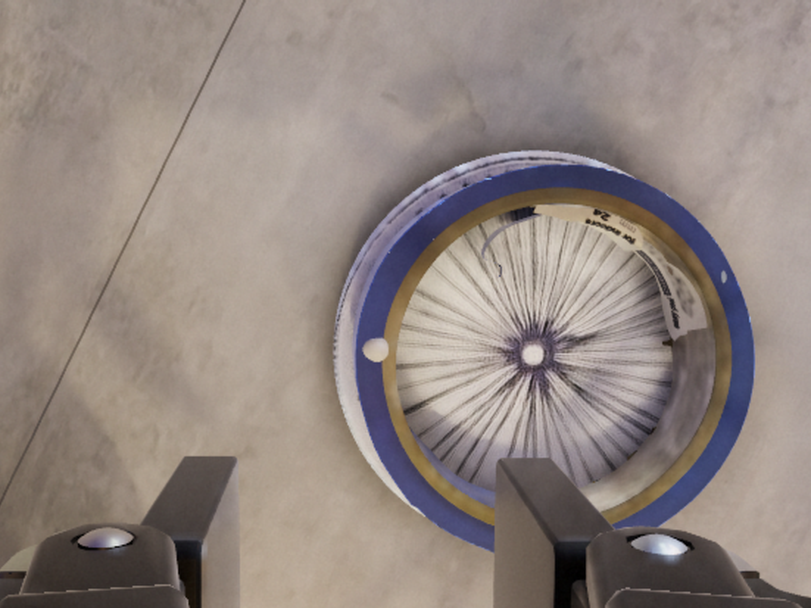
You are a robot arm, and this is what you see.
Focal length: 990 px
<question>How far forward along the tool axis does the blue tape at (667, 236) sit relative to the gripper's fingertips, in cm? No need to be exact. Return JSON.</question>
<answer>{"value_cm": 10}</answer>
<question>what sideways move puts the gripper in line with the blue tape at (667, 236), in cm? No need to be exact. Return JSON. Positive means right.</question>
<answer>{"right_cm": 7}</answer>
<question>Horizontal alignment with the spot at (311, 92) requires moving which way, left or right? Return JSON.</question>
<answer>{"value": "left"}</answer>
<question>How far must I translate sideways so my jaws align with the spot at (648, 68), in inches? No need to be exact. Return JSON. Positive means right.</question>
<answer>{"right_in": 3}</answer>
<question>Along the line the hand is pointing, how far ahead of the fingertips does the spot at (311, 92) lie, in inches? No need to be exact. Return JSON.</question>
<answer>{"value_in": 5}</answer>
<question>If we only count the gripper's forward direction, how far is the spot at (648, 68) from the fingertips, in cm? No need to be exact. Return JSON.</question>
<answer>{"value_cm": 14}</answer>
